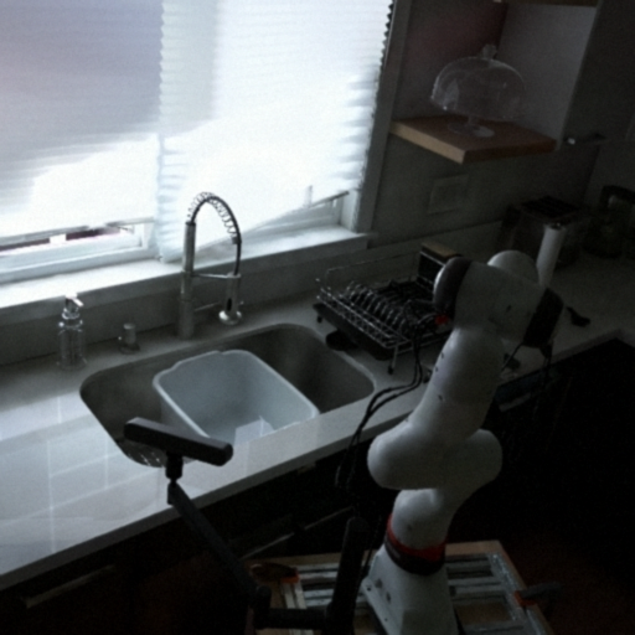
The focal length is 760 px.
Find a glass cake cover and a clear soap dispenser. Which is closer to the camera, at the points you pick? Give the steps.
Glass cake cover: pixel (497, 96), depth ≈ 210.3 cm
Clear soap dispenser: pixel (75, 349), depth ≈ 182.6 cm
Compare the depths: 182.6 < 210.3
Answer: clear soap dispenser
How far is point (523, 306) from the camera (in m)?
1.224
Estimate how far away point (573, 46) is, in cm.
222.1
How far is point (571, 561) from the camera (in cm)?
279.4
